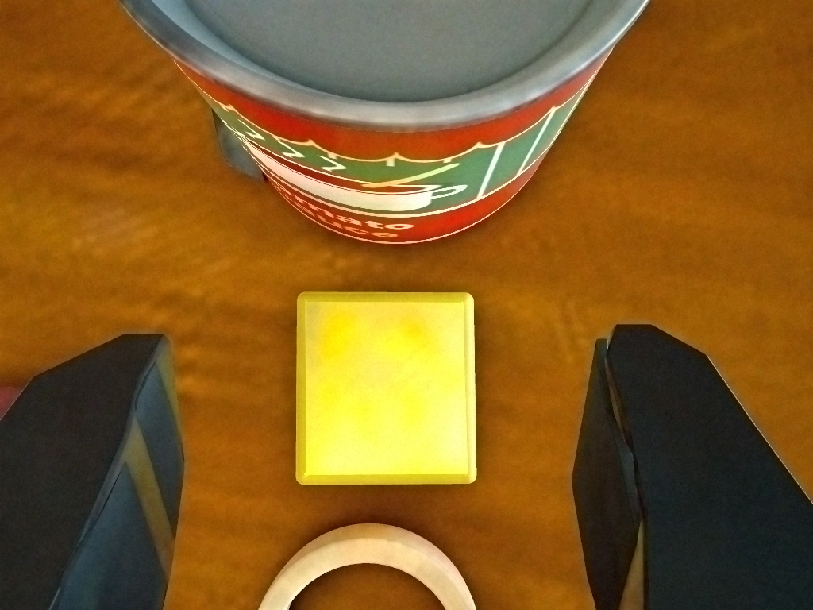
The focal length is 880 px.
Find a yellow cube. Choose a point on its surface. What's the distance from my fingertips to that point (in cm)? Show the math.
Where the fingertips would meet: pixel (377, 388), depth ~ 10.3 cm
Yellow cube: pixel (355, 364), depth ~ 14.2 cm
Forward = object depth - fingertip depth = 14.2 - 10.3 = 3.9 cm
Right of the fingertips ~ -0.5 cm
Down from the fingertips ~ 0.0 cm
Straight-line distance = sqrt(forward**2 + right**2 + down**2) = sqrt(3.9**2 + (-0.5)**2 + 0.0**2) = 3.9 cm
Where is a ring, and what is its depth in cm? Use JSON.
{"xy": [286, 584], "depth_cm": 15.3}
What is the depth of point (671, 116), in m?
0.175
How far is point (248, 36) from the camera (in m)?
0.104
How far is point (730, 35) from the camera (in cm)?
17.6
